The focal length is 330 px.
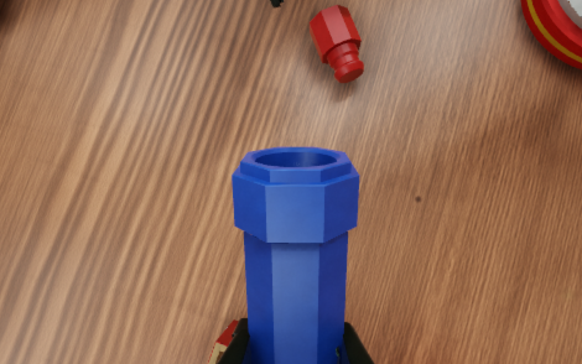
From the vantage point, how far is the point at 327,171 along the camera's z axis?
7.5cm

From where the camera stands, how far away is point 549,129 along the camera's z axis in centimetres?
21.8

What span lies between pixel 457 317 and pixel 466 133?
0.120 meters

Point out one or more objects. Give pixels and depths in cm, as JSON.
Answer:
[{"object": "stopper", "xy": [342, 46], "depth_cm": 21.0}, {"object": "blue tube", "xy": [294, 277], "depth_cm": 8.1}]

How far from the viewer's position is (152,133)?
23.8cm

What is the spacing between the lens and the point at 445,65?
228 millimetres

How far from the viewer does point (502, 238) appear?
0.213 m

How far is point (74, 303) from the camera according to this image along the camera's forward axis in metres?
0.228

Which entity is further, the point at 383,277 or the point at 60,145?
the point at 60,145

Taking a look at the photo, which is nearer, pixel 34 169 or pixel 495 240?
pixel 495 240

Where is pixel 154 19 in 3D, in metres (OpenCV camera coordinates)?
(-0.101, -0.121, 0.249)

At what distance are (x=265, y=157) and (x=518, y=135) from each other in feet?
0.671

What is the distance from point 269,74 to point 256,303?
0.603 ft

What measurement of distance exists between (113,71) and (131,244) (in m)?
0.126

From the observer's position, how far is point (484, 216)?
0.705 ft

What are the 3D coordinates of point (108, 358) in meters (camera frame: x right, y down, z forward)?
(-0.119, 0.115, 0.222)

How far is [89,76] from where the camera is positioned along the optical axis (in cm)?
24.7

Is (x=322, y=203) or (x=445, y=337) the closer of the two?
(x=322, y=203)
